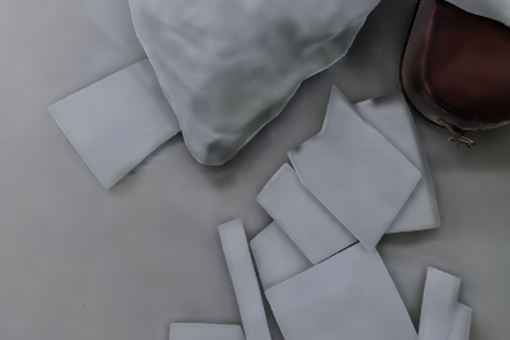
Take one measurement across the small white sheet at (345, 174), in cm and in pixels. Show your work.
Actual size ≈ 9.3 cm
Endpoints: (318, 201), (383, 137)
Apparent size = √((383 - 318)² + (201 - 137)²) = 91 px
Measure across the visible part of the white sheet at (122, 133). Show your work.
Actual size ≈ 10.9 cm
Endpoints: (97, 81), (138, 164)
Apparent size = √((138 - 97)² + (164 - 81)²) = 93 px
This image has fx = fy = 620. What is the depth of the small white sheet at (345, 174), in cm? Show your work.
Distance from the camera = focal length × actual size / apparent size = 620 × 9.3 / 91 = 63.4 cm
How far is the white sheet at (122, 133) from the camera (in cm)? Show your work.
Distance from the camera = focal length × actual size / apparent size = 620 × 10.9 / 93 = 72.7 cm
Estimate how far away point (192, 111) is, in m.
0.656
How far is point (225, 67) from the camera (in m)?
0.623
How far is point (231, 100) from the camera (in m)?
0.647
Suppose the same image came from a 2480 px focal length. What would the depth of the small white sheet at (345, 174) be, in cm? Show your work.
Distance from the camera = focal length × actual size / apparent size = 2480 × 9.3 / 91 = 253.5 cm
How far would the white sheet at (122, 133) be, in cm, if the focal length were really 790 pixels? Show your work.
Distance from the camera = focal length × actual size / apparent size = 790 × 10.9 / 93 = 92.6 cm
